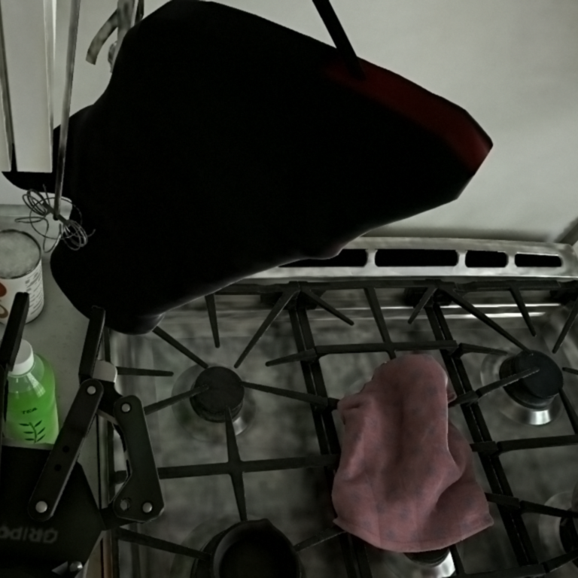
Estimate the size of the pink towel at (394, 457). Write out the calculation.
Actual size: about 21.4 cm
Edges: (371, 379), (422, 551)
Size in the image = sqrt((422 - 371)^2 + (551 - 379)^2) = 179 px
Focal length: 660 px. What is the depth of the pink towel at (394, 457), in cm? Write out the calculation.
Depth = focal length * actual size / size in the image = 660 * 21.4 / 179 = 78.9 cm
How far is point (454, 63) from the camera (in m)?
0.754
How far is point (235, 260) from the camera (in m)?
0.372
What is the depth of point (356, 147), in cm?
27.3
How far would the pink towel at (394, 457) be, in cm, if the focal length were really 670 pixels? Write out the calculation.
Depth = focal length * actual size / size in the image = 670 * 21.4 / 179 = 80.1 cm
